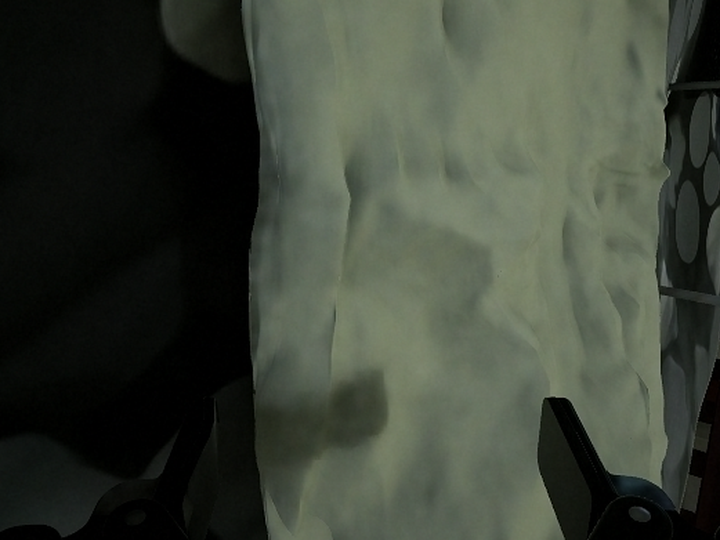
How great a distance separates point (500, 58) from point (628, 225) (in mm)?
178

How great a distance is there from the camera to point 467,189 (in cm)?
18.9

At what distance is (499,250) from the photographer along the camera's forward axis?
0.665ft

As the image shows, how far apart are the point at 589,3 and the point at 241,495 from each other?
8.64 inches

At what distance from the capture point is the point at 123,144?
0.551ft

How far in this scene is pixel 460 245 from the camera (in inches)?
7.69

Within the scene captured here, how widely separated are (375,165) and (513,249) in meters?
0.059

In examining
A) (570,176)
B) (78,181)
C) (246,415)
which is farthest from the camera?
(570,176)

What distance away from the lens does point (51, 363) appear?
0.619ft

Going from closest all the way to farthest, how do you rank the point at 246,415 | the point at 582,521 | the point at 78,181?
1. the point at 582,521
2. the point at 78,181
3. the point at 246,415

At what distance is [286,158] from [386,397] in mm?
85

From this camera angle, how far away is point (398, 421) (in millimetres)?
216

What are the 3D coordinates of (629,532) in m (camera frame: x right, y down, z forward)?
(0.050, 0.049, 0.128)

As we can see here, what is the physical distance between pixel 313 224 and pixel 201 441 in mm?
57

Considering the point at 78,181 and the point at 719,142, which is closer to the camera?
the point at 78,181

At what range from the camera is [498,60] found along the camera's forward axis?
19.0 centimetres

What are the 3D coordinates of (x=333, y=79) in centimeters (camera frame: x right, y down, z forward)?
(-0.6, -4.5, 15.3)

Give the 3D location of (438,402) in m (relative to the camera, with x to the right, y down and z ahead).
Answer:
(0.026, 0.044, 0.227)

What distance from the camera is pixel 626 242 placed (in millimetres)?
333

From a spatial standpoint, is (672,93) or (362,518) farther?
(672,93)

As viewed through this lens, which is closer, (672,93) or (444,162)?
(444,162)

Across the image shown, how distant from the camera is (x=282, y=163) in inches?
6.12

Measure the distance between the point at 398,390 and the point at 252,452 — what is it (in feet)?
0.179
